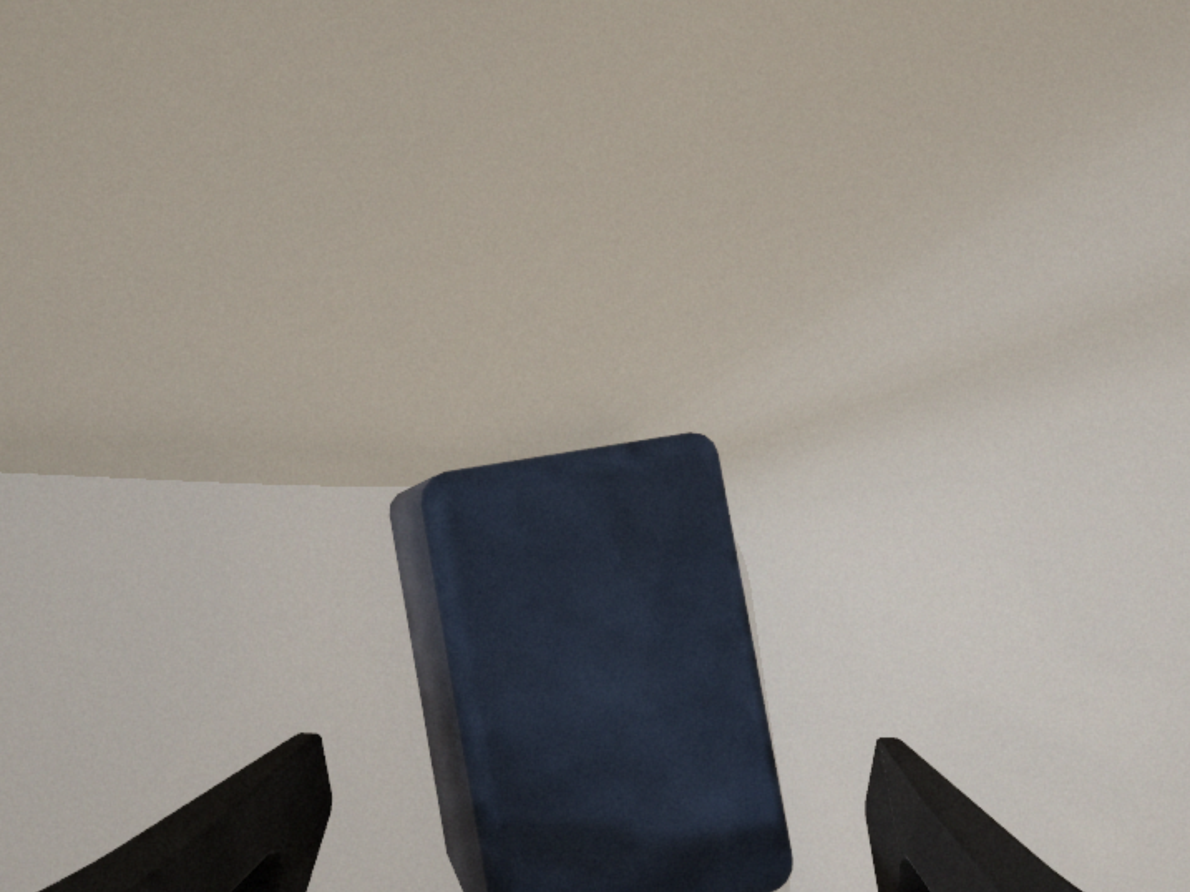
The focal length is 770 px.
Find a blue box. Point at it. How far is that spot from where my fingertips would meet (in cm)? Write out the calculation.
Where the fingertips would meet: pixel (596, 771), depth ≈ 10.9 cm
Blue box: pixel (639, 630), depth ≈ 10.8 cm
Forward = object depth − fingertip depth = 10.8 − 10.9 = -0.1 cm
Right of the fingertips ≈ 0.6 cm
Down from the fingertips ≈ -2.0 cm
Straight-line distance = √(forward² + right² + down²) = √((-0.1)² + 0.6² + (-2.0)²) = 2.1 cm
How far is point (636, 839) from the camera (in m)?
0.105
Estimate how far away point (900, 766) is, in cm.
9.6
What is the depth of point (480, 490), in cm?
10.1
